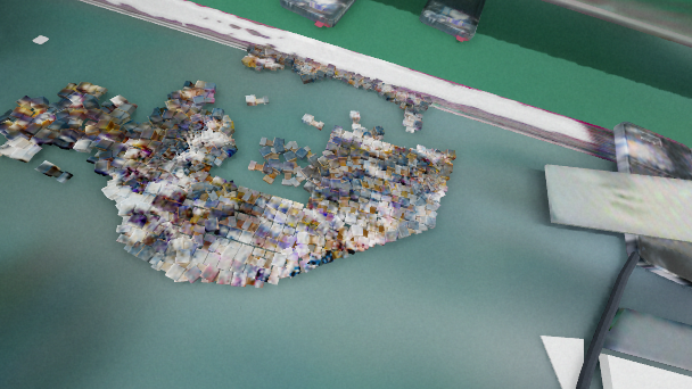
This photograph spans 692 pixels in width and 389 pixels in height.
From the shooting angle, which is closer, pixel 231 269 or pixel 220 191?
pixel 231 269

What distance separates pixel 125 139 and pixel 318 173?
15.8cm

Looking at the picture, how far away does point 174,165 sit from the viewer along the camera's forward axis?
186 millimetres

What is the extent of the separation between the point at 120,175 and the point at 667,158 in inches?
20.70

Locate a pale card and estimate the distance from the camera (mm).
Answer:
(578, 199), 225 mm

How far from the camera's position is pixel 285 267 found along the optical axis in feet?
0.556

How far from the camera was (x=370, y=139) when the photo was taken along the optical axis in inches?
8.89

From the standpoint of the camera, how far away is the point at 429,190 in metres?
0.214

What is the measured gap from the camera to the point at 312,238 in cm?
18.1

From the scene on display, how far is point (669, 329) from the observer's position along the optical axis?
200 millimetres

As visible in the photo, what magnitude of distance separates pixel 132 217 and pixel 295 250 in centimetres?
11.4

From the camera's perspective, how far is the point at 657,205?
237 millimetres

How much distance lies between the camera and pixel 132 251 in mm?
156

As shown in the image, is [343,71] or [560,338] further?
[343,71]

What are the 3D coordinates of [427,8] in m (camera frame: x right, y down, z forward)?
(0.125, -0.285, 0.369)

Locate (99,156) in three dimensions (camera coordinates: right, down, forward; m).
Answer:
(-0.186, -0.029, 0.178)

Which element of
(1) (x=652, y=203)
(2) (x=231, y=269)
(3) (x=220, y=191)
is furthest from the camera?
(1) (x=652, y=203)

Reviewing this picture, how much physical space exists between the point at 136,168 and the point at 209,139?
0.185ft
